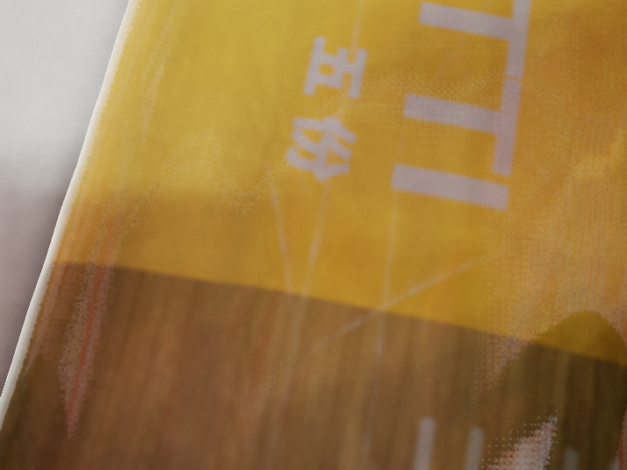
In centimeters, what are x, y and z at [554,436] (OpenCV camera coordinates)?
(2.8, 2.3, 9.2)

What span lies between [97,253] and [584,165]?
63 millimetres

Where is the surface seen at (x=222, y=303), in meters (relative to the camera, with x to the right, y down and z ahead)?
(-0.011, 0.008, 0.092)

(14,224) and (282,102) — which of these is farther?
(14,224)

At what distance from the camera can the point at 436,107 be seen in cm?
10.2

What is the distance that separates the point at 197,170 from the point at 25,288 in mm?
44

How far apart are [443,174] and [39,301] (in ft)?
0.173

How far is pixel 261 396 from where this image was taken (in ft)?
0.289

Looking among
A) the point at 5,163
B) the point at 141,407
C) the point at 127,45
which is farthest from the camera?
the point at 5,163

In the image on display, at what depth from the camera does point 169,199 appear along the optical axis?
97mm

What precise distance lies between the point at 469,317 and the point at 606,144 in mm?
32

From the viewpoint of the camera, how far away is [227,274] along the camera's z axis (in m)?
0.094

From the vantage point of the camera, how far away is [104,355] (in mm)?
91

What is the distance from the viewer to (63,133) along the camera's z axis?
134 millimetres

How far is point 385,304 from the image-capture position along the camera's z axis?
93 mm

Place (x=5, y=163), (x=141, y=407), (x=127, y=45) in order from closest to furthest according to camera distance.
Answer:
(x=141, y=407)
(x=127, y=45)
(x=5, y=163)

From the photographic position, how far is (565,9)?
11.0cm

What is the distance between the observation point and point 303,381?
0.292 feet

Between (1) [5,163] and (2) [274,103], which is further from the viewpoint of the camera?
(1) [5,163]

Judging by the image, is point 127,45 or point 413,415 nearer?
point 413,415

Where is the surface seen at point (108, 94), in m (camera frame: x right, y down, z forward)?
(-0.028, -0.019, 0.107)
